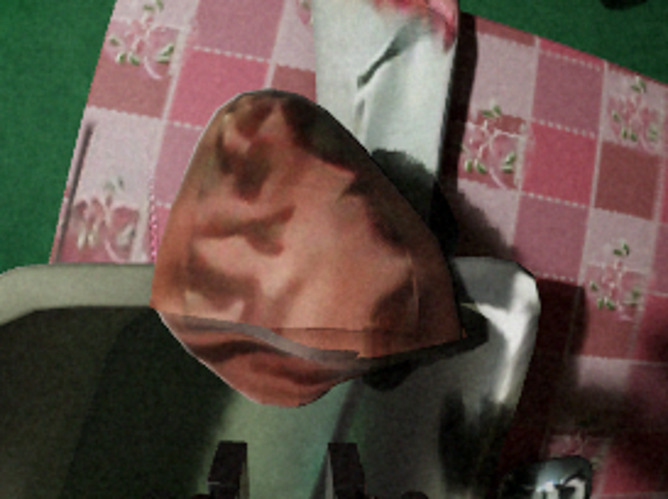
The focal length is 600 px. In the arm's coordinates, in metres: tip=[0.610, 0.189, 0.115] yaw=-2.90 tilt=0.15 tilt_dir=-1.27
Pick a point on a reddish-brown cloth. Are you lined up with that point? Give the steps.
Reddish-brown cloth: pixel (353, 280)
Going straight down, the gripper lands at: (293, 369)
Offset right in the picture ≈ 0.023 m
Offset up in the picture ≈ 0.044 m
Picture right, in the arm's axes = (cos(yaw), sin(yaw)) = (cos(-2.90), sin(-2.90)) = (-0.971, -0.239)
Picture up, in the arm's axes = (-sin(yaw), cos(yaw)) = (0.239, -0.971)
Move = offset right × picture right + offset up × picture up = 0.023 × (-0.971, -0.239) + 0.044 × (0.239, -0.971) = (-0.012, -0.048) m
New position = tip + move = (0.610, 0.189) + (-0.012, -0.048) = (0.598, 0.141) m
Length of the move = √((-0.012)² + (-0.048)²) = 0.049 m
Lined up (within 0.02 m)? 0.049 ≥ 0.02, so no
